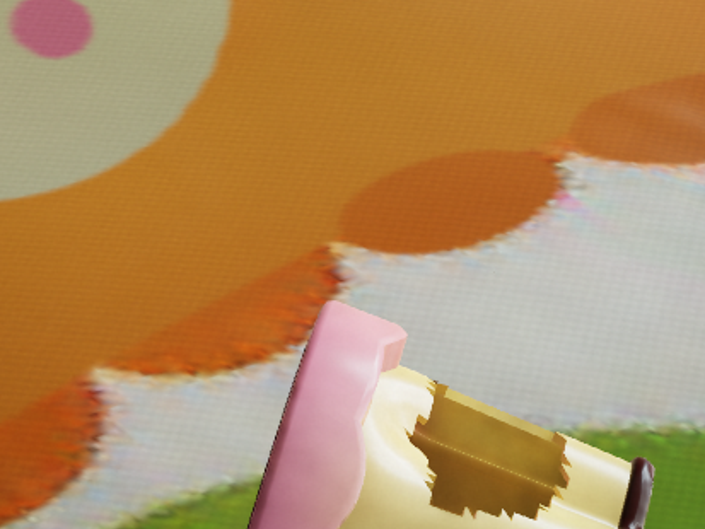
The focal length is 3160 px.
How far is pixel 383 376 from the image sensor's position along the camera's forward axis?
0.36 metres

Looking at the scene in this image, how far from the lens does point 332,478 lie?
343mm

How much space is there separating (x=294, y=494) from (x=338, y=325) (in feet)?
0.08

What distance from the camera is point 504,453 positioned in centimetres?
37.4

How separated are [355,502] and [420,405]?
0.02 metres

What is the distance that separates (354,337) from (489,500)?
0.132ft

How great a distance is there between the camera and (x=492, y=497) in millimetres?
387

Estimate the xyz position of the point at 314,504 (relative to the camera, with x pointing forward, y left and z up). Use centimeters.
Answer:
(34.2, 0.4, -2.6)

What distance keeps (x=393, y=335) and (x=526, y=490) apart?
34 millimetres

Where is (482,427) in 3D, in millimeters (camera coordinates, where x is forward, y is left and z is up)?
(373, -15, -19)

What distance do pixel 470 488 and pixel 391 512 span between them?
0.136ft

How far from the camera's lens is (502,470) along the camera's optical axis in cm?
38.3

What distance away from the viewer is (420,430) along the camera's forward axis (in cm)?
37.7

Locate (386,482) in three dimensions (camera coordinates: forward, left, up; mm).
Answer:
(349, -4, -24)

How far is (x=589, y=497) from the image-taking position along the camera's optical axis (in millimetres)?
360

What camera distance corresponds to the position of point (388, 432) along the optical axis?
1.165ft

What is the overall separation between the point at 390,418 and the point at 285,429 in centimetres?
1.7

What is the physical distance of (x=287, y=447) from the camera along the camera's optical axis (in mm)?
344
